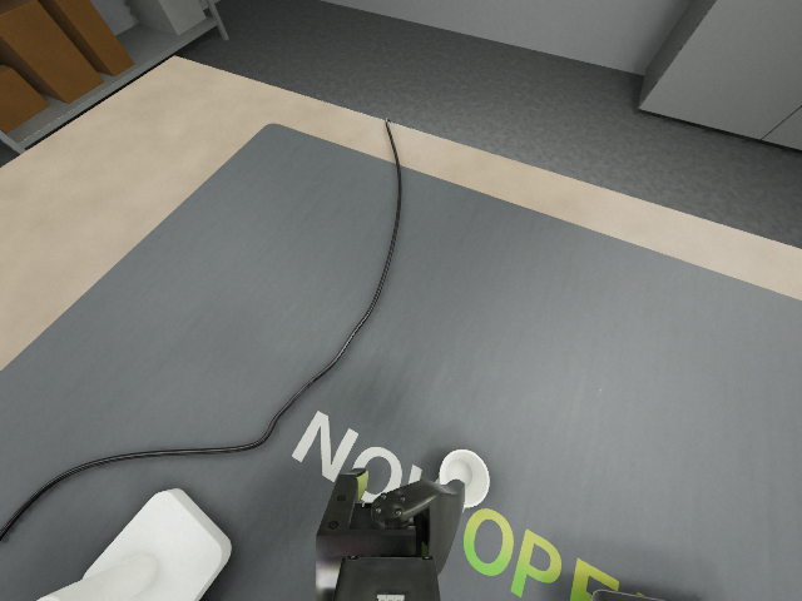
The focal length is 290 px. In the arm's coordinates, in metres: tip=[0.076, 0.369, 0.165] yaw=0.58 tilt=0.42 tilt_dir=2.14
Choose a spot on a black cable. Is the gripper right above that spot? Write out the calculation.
Black cable: at (138, 453)
Spot straight below the gripper: (393, 464)
Error right in the picture ≈ -0.208 m
Error up in the picture ≈ 0.009 m
Picture right, in the arm's axes = (cos(yaw), sin(yaw)) = (cos(0.58), sin(0.58)) = (0.836, 0.548)
Picture up, in the arm's axes = (-sin(yaw), cos(yaw)) = (-0.548, 0.836)
Move = error right · picture right + error up · picture up = -0.208 · (0.836, 0.548) + 0.009 · (-0.548, 0.836) = (-0.179, -0.106) m
New position = tip + move = (0.076, 0.369) + (-0.179, -0.106) = (-0.103, 0.263) m
Length of the move = √((-0.179)² + (-0.106)²) = 0.208 m
Lined up (within 0.02 m)? 0.208 ≥ 0.02, so no
